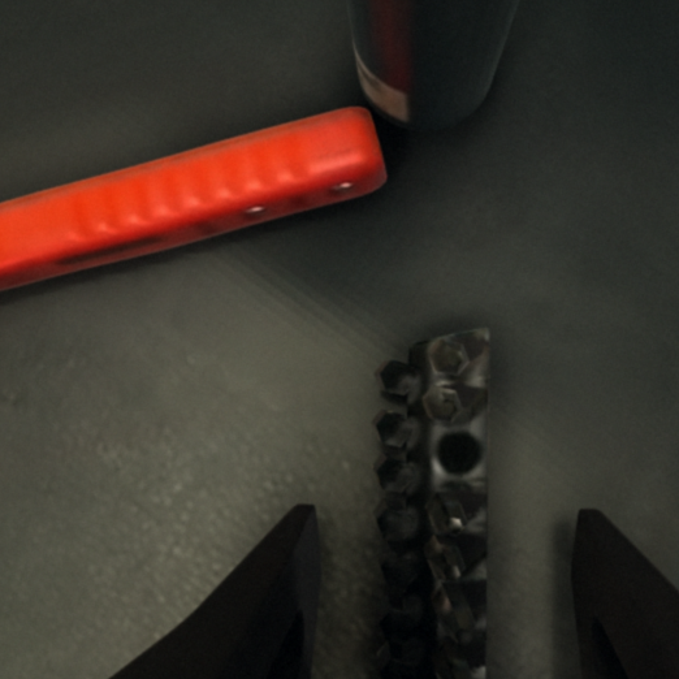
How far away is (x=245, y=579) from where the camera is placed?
8.5 cm

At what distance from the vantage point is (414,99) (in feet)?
0.377

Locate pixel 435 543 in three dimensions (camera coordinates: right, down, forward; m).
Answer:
(0.016, 0.033, 0.116)

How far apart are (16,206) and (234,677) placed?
0.281 ft

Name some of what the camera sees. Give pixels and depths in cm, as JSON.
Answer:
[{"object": "black screwdriver bit strip", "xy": [432, 561], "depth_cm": 11.3}]

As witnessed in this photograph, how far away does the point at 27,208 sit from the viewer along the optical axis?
0.121 metres

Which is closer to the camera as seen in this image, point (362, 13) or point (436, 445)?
point (362, 13)

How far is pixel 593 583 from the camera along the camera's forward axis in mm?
92

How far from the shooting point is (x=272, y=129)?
0.117 meters

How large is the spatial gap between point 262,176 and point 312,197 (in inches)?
0.41

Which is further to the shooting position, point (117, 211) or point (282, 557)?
point (117, 211)

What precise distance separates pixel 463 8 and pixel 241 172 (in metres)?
0.046

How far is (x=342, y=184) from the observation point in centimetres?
12.0

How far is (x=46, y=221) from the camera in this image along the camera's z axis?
0.121m

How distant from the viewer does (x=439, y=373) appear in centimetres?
12.1

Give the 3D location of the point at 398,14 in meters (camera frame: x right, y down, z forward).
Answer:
(0.007, -0.040, 0.087)

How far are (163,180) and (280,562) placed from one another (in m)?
0.064

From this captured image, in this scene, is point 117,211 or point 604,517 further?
point 117,211
